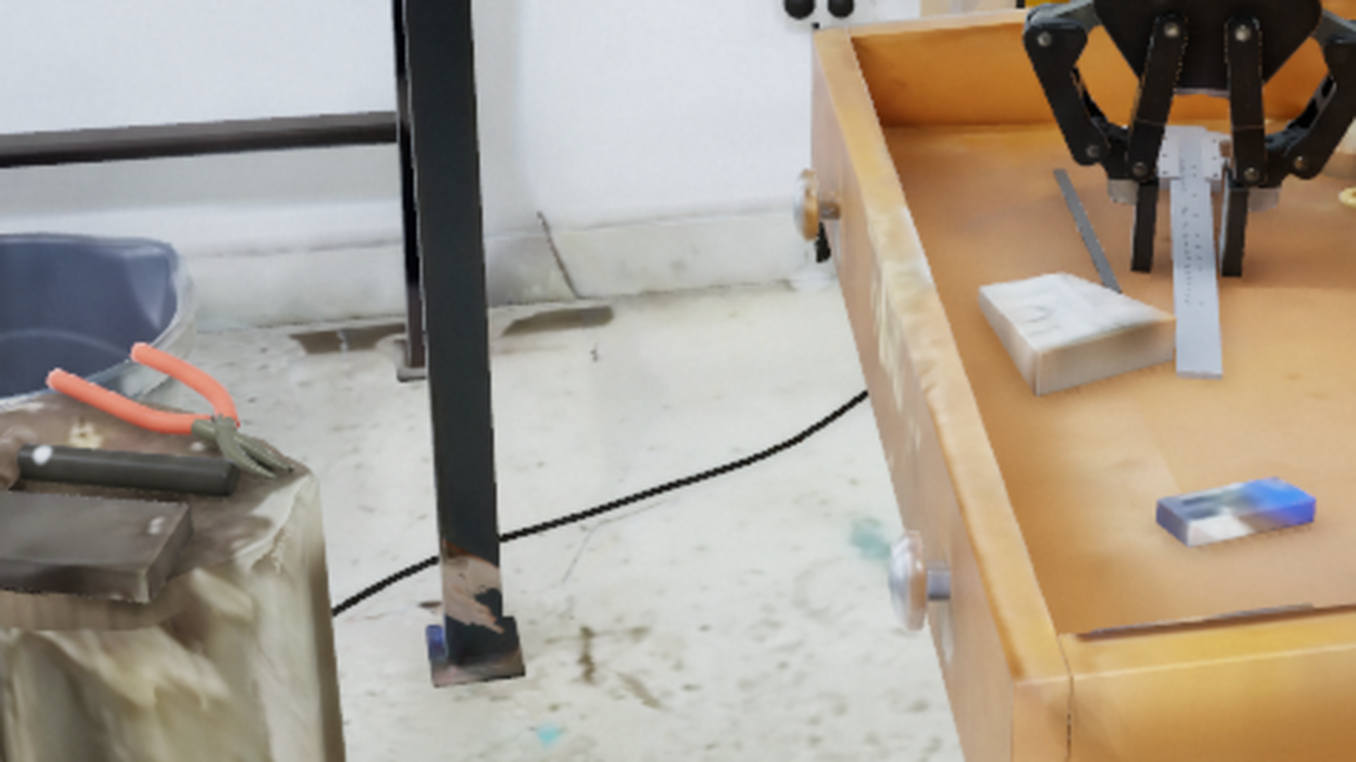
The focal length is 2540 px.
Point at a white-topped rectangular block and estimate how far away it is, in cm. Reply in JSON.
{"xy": [1051, 329], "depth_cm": 89.4}
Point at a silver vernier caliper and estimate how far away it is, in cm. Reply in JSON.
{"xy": [1183, 146], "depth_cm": 108.2}
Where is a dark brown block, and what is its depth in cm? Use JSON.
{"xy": [127, 552], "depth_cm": 128.1}
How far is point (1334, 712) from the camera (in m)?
0.645
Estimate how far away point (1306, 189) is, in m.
1.055
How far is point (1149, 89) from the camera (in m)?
0.939
